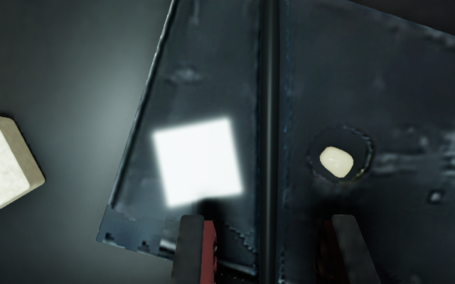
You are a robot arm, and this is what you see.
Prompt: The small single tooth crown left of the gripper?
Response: No

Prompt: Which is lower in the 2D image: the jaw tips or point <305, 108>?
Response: The jaw tips

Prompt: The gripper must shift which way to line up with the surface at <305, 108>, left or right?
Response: Right

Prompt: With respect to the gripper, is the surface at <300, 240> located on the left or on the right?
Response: Right

